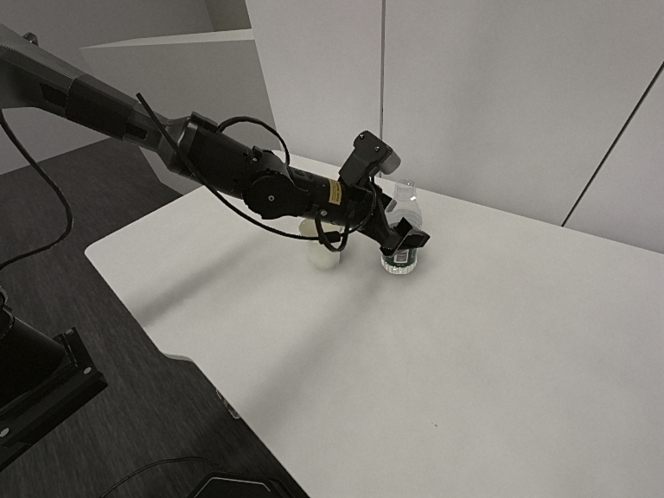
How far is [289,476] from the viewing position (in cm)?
86.1

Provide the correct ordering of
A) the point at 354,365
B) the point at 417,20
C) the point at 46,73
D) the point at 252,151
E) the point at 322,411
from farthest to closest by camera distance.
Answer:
the point at 417,20 → the point at 354,365 → the point at 322,411 → the point at 252,151 → the point at 46,73

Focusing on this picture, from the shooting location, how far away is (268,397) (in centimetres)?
34.3

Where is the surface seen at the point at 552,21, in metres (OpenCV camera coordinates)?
(0.316, -0.327, 0.379)

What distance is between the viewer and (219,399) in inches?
41.68

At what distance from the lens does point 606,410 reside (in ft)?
0.970

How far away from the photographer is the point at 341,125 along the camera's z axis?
719 mm

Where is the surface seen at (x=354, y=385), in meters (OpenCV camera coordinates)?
(0.030, 0.177, 0.343)

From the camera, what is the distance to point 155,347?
49.60 inches

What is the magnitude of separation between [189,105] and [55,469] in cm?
156.5

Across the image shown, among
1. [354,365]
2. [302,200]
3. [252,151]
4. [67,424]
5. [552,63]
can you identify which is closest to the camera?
[252,151]

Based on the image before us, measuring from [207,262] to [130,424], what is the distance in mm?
968

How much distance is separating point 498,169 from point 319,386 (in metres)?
0.529

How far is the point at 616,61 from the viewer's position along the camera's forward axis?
364 millimetres

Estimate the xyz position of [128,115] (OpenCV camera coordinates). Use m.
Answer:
(-0.166, -0.109, 0.215)

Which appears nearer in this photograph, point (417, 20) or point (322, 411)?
point (322, 411)

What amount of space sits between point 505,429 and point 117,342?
5.332ft

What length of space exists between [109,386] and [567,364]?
1564mm

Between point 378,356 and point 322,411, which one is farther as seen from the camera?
point 378,356

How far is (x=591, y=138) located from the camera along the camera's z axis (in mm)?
425

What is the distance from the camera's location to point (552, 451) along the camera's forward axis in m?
0.275

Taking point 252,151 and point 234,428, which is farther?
point 234,428

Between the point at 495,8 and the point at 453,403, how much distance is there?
22.53 inches
